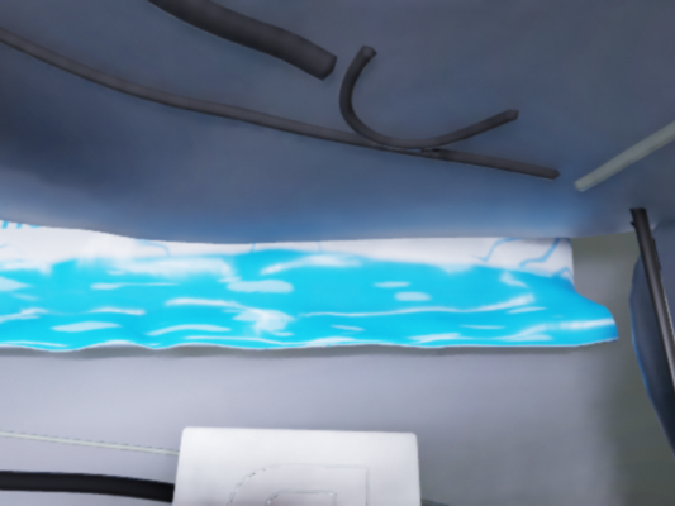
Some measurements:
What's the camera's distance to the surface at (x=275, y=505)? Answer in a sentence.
The depth is 14.7 centimeters.
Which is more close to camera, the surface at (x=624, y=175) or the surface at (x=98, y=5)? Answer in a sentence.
That's the surface at (x=98, y=5).
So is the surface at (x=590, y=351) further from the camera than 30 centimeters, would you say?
no
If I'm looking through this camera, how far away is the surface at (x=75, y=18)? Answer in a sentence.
It's 12.0 centimeters away.
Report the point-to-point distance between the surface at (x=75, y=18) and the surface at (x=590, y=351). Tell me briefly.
Just about 16.7 centimeters.
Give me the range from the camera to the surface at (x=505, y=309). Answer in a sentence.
It's roughly 20.2 centimeters from the lens.
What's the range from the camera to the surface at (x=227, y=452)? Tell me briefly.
15.3 centimeters.
